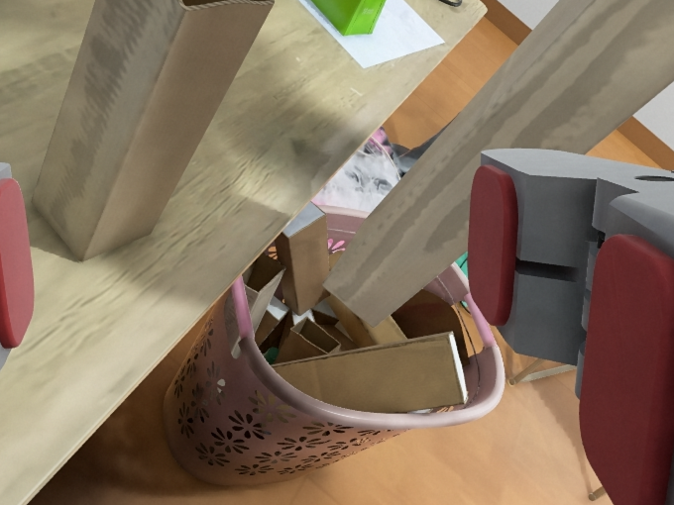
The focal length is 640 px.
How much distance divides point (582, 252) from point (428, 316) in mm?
1091

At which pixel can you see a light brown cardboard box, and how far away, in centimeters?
[606,55], 29.5 centimeters

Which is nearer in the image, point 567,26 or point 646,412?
point 646,412

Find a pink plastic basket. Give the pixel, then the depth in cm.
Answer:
(267,382), 80.6 cm

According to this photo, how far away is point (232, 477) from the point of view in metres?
1.127

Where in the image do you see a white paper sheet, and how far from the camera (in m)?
[409,34], 0.834 m

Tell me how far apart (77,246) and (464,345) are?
850mm

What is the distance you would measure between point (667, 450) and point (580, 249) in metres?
0.051

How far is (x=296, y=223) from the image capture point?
95.1 cm

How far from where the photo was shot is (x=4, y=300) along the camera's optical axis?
11.0 cm

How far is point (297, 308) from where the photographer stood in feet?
3.517

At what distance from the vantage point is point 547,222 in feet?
0.380

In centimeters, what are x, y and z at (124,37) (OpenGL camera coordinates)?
(-9.9, 10.0, -28.9)

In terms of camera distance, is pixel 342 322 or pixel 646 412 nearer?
pixel 646 412

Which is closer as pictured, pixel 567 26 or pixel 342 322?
pixel 567 26

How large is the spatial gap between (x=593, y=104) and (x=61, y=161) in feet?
0.918

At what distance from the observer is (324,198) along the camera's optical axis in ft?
5.020

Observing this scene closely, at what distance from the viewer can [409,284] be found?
41.8cm

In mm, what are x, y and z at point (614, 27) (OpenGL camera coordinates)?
(120, 98, -288)

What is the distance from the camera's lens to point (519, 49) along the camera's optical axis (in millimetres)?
379
